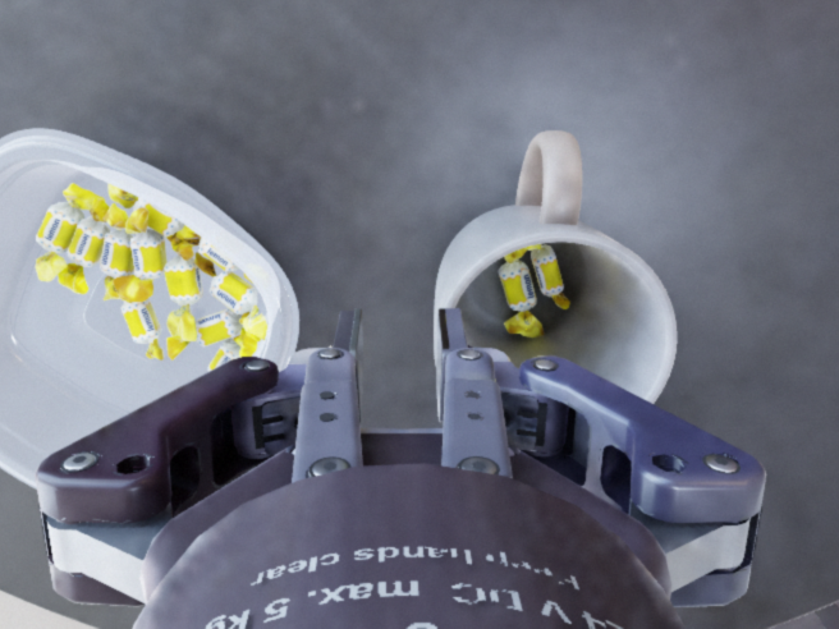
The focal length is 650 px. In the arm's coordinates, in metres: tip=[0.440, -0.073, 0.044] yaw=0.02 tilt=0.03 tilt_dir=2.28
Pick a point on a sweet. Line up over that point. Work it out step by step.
Sweet: at (148, 331)
Spot straight below the gripper: (402, 247)
Gap right in the picture ≈ -0.133 m
Gap up in the picture ≈ -0.042 m
Picture right, in the arm's axes = (cos(yaw), sin(yaw)) = (cos(0.02), sin(0.02)) = (1.000, 0.020)
Picture up, in the arm's axes = (-sin(yaw), cos(yaw)) = (-0.020, 1.000)
Move = gap right × picture right + gap up × picture up = -0.133 × (1.000, 0.020) + (-0.042) × (-0.020, 1.000) = (-0.132, -0.045) m
Target = tip + move = (0.440, -0.073) + (-0.132, -0.045) = (0.308, -0.118) m
Distance to move = √((-0.132)² + (-0.045)²) = 0.139 m
Lined up before moving (within 0.02 m)? 0.139 ≥ 0.02, so no
